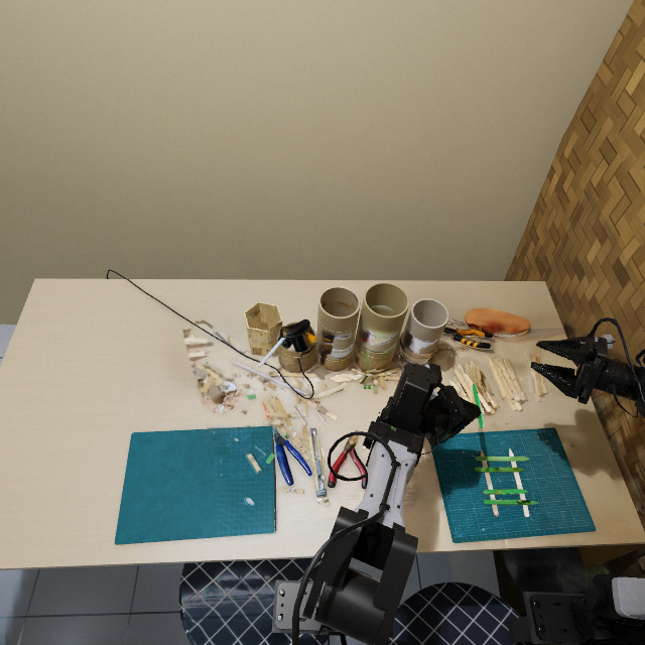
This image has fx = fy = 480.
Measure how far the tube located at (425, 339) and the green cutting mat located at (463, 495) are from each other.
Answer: Approximately 13 inches.
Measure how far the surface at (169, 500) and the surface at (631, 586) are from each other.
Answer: Approximately 31 inches.
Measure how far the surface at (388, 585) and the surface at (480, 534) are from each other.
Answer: Approximately 20 inches.
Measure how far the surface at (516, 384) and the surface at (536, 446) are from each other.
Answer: Approximately 6 inches.
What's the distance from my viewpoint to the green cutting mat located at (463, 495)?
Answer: Approximately 39 inches.
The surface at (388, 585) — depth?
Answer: Approximately 20 inches.
